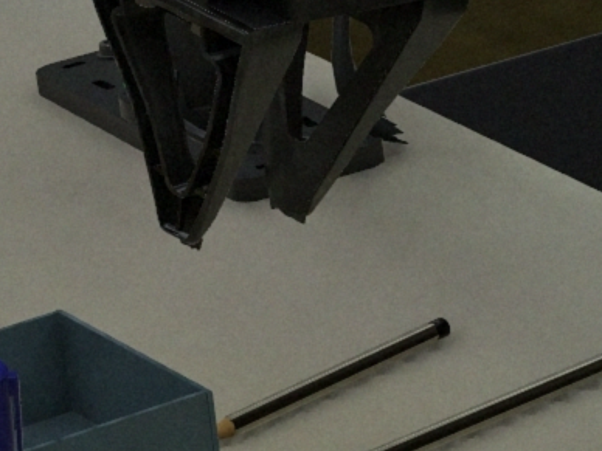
From the lens, the point at <328, 166> is about 4.0 ft away.
Out of the point at <87, 59> and the point at <346, 112>, closest to the camera is the point at <346, 112>.
The distance separating the point at <87, 59> and the point at <239, 86> is roughly 2.9 ft.
In this image, the depth of the point at <297, 179> is roughly 4.0 ft.
